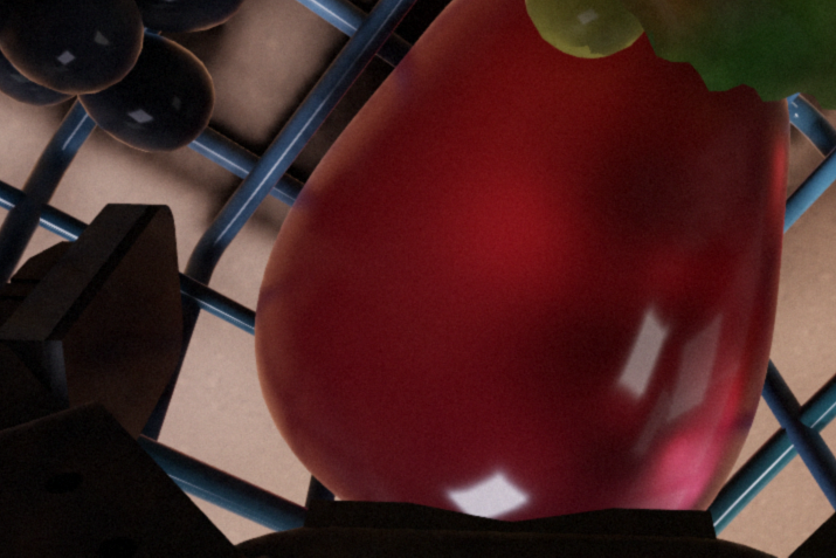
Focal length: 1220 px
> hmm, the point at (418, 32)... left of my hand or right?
left
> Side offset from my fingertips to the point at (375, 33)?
left 2.1 centimetres
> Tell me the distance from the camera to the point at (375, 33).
approximately 17.8 centimetres
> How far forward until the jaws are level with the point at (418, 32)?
approximately 3.8 centimetres
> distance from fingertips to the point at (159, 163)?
approximately 6.7 centimetres
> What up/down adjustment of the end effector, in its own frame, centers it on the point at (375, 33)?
up 2.3 centimetres
